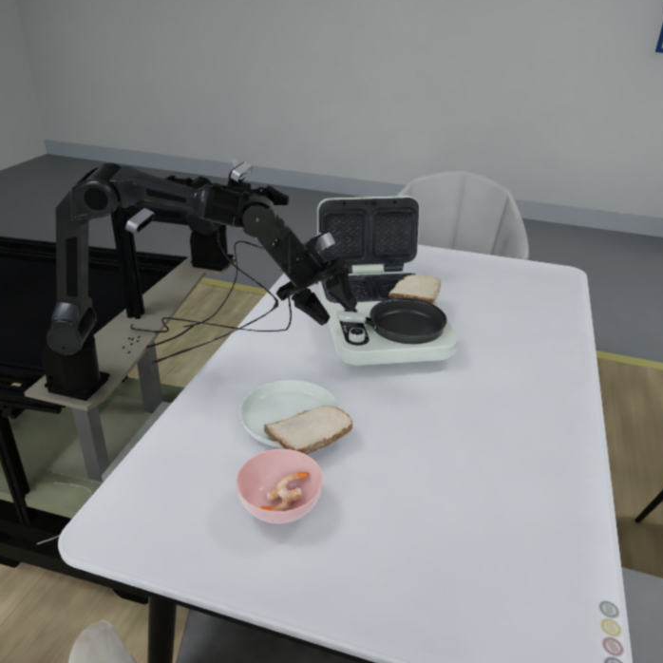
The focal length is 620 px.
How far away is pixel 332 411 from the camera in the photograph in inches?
43.52

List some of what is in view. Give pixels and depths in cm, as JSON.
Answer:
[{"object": "round frying pan", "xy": [416, 319], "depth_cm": 136.6}]

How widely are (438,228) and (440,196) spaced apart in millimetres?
102

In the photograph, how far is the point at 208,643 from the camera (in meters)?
1.049

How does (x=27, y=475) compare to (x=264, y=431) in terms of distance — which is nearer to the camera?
(x=264, y=431)

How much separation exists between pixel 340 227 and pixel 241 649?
92.2 centimetres

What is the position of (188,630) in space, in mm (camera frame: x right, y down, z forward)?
(-246, 515, 1072)

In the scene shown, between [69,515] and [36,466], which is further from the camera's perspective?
[36,466]

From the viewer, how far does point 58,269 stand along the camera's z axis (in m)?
1.057

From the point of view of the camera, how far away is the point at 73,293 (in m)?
1.077

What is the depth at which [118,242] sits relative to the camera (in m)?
1.339

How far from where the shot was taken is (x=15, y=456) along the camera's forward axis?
146.1 centimetres

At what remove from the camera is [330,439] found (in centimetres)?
103.7

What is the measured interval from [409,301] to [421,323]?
0.202 feet

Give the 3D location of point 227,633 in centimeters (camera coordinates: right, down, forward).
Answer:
(-17.7, 51.5, 106.3)

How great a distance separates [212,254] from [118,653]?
104.2cm

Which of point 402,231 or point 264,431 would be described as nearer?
point 264,431

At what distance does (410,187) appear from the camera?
1.933 meters
